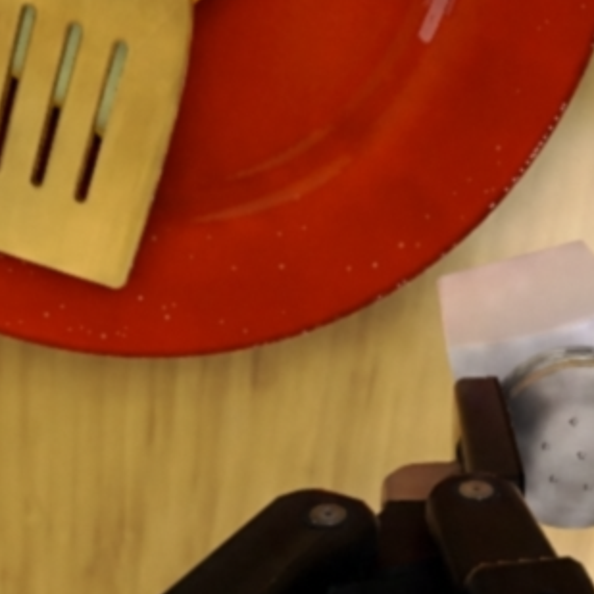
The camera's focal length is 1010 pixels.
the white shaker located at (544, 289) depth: 7.5 in
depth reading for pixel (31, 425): 13.3 in
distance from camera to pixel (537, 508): 6.5 in
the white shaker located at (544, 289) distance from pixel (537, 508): 1.8 in
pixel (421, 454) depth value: 13.0 in
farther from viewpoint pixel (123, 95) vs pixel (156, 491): Pixel (156, 491)
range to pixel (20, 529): 13.8 in
